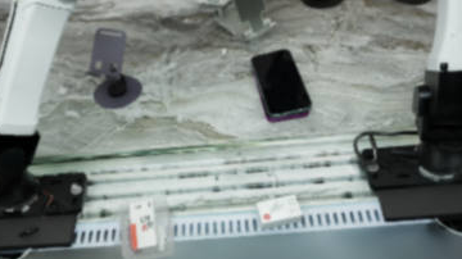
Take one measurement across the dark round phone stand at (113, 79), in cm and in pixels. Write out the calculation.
Real size ≈ 13.6 cm
Edge pixels: (97, 29), (122, 107)
Size in the image = √((122 - 97)² + (107 - 29)²) = 82 px
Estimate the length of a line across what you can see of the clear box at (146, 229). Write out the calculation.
Real size ≈ 6.7 cm
Edge pixels: (120, 233), (170, 226)
Size in the image = √((170 - 120)² + (233 - 226)²) = 50 px
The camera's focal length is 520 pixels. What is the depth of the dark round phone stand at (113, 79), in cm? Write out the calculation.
Distance = focal length × real size / size in the image = 520 × 13.6 / 82 = 86.2 cm
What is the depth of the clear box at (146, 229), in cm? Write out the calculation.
Distance = focal length × real size / size in the image = 520 × 6.7 / 50 = 69.7 cm
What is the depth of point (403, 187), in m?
0.711
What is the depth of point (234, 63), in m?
0.937
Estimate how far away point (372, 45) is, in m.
0.929
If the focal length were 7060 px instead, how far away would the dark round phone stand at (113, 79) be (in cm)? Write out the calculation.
Distance = focal length × real size / size in the image = 7060 × 13.6 / 82 = 1170.9 cm
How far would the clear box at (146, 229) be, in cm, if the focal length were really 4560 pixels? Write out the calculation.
Distance = focal length × real size / size in the image = 4560 × 6.7 / 50 = 611.0 cm
